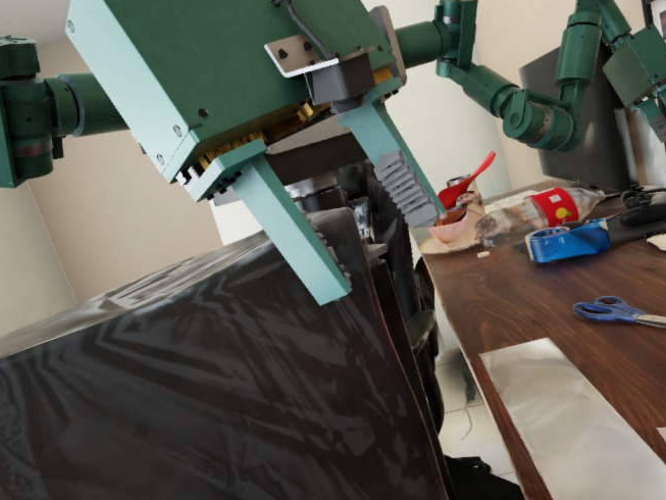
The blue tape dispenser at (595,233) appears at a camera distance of 985 mm.
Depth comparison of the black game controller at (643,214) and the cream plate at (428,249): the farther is the cream plate.
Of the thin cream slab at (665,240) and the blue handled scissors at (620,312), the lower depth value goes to the blue handled scissors.
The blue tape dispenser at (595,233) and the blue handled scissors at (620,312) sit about 329 mm from each other.
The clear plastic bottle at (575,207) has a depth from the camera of 1196 mm.
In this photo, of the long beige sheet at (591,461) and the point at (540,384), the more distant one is the point at (540,384).
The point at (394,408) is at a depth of 415 mm.
